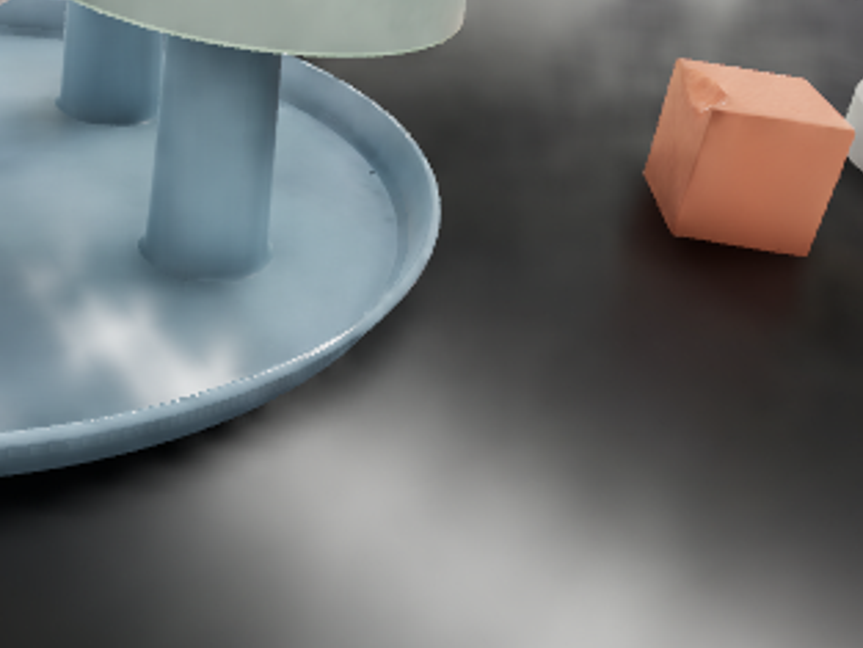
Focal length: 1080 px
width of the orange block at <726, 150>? 46 millimetres
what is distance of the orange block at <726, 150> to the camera 247 millimetres
